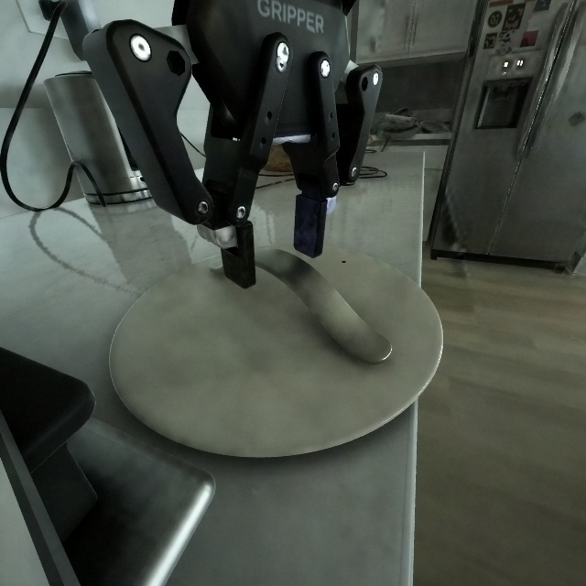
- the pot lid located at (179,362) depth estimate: 14.1 cm
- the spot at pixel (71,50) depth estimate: 51.8 cm
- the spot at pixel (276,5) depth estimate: 9.9 cm
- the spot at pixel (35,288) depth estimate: 24.0 cm
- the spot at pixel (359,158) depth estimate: 16.9 cm
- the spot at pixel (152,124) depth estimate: 8.6 cm
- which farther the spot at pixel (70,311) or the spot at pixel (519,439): The spot at pixel (519,439)
